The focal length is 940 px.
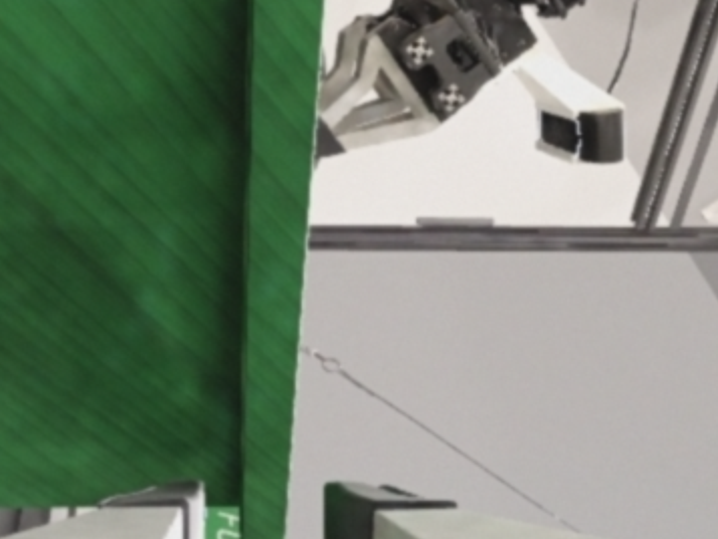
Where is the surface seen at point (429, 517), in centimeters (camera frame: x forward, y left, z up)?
(12.6, -0.9, -3.2)

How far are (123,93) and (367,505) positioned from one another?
66 millimetres

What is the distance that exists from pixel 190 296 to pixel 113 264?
0.51 inches

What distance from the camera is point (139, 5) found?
0.106 m

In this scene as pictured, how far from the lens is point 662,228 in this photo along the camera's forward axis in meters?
1.067

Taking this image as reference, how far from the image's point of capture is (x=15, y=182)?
4.77 inches

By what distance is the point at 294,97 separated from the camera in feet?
0.336

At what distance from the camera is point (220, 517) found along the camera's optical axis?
0.531 m

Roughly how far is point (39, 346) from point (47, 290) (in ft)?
0.042

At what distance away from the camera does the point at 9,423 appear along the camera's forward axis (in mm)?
156

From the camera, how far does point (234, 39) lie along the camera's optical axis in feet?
0.362

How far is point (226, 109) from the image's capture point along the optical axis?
11.7 centimetres

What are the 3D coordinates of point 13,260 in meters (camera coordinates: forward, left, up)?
(0.131, 0.050, 0.001)

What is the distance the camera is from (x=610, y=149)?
1.762ft

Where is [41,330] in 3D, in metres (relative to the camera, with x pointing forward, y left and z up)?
(0.142, 0.049, -0.010)
